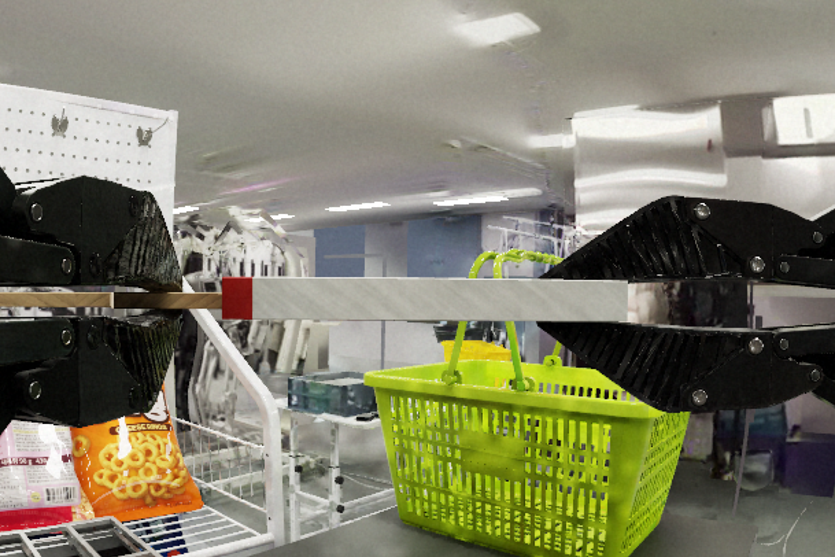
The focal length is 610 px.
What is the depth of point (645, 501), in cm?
56.1
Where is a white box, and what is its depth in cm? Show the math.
Location: (289, 301)
Opposite edges: (222, 299), (627, 299)
Size in the image = 627 − 222 = 405 px
Actual size ≈ 11.8 cm
Depth = focal length × actual size / size in the image = 610 × 11.8 / 405 = 17.8 cm
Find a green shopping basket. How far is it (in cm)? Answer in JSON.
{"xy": [468, 386], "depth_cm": 59.7}
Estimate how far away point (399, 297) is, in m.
0.168
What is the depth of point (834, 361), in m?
0.160
